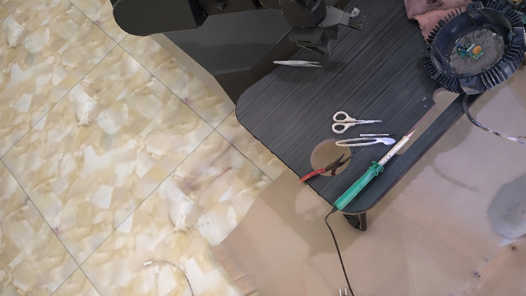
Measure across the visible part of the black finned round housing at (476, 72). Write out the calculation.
Physical size ~ 14.9 cm
Edge pixels: (428, 72), (514, 72)
Size in the image = 514 - 428 = 86 px
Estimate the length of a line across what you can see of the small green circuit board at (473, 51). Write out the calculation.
Physical size ~ 4.9 cm
Edge pixels: (456, 50), (483, 52)
Size in the image = sqrt((483 - 456)**2 + (52 - 50)**2) = 27 px
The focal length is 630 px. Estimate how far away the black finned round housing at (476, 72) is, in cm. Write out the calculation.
Depth = focal length * physical size / size in the image = 630 * 14.9 / 86 = 109.2 cm
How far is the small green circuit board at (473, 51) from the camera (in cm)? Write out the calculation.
Depth = focal length * physical size / size in the image = 630 * 4.9 / 27 = 114.3 cm
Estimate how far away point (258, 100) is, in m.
1.333
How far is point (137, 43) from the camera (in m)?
1.918
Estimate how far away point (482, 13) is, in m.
1.168
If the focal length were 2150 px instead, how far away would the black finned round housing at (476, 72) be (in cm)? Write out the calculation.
Depth = focal length * physical size / size in the image = 2150 * 14.9 / 86 = 372.5 cm
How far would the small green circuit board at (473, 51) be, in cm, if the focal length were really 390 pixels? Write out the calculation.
Depth = focal length * physical size / size in the image = 390 * 4.9 / 27 = 70.8 cm
